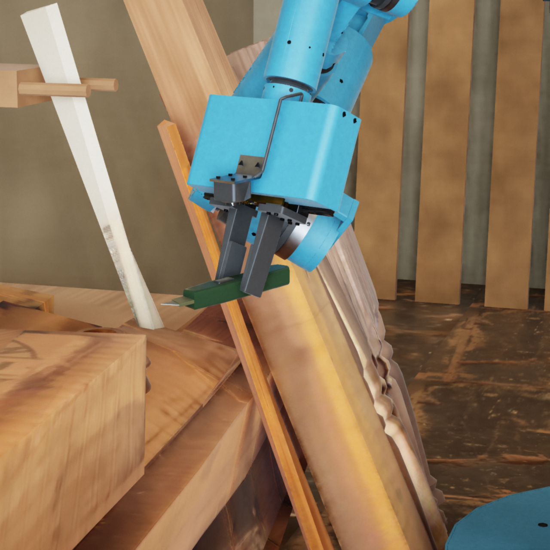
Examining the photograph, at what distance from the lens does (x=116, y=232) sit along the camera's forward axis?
2.12 meters

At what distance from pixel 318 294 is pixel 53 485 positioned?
2.775 feet

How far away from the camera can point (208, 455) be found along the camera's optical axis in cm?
174.1

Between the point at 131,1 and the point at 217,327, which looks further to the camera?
the point at 217,327

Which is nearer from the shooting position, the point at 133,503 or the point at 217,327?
the point at 133,503

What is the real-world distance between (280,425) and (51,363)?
24.05 inches

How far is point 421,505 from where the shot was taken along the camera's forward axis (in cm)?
233.4

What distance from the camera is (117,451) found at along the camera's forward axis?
1.47 meters

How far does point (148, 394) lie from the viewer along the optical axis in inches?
74.19

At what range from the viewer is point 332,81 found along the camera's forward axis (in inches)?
63.80

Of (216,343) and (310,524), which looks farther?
(216,343)

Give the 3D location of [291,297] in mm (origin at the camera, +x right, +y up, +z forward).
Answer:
(23, -31, 2040)

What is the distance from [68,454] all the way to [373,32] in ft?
2.19

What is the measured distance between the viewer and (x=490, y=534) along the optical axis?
6.295 ft

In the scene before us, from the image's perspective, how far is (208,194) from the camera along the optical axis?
1.35 m

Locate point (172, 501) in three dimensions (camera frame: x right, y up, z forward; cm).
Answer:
(-10.9, -24.0, 159.4)

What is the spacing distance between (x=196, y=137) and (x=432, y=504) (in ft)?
2.38
